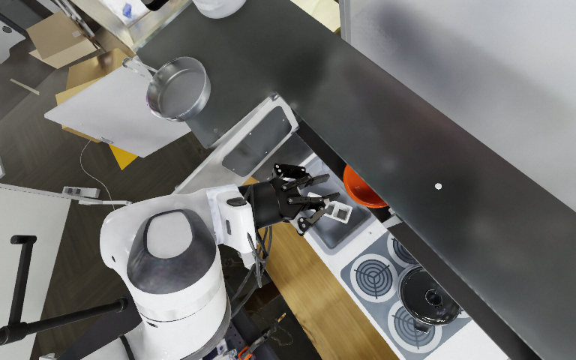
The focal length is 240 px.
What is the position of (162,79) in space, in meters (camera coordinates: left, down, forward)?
(0.235, -0.187, 0.449)

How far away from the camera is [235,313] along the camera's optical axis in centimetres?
37.8

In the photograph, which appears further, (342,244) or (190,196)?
(342,244)

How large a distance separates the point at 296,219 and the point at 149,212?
21.2cm

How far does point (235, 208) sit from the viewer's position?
0.298m

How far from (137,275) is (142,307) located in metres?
0.038

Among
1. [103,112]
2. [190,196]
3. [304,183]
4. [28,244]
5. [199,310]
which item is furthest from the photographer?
[28,244]

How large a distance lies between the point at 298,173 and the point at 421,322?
42.5cm

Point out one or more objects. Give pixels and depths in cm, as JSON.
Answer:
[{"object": "metal pan", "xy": [187, 79], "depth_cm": 44.7}]

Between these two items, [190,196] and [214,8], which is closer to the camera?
[190,196]

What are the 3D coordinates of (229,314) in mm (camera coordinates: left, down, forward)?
(81, 187, 332)

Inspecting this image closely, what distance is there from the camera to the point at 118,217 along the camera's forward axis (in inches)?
11.67

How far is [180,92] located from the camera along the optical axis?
0.444 m

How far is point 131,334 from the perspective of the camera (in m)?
0.288

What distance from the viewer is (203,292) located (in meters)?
0.252

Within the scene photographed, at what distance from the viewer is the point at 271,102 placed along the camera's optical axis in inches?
16.46

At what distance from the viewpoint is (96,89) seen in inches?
21.01

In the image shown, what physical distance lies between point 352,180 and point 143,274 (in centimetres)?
37.0
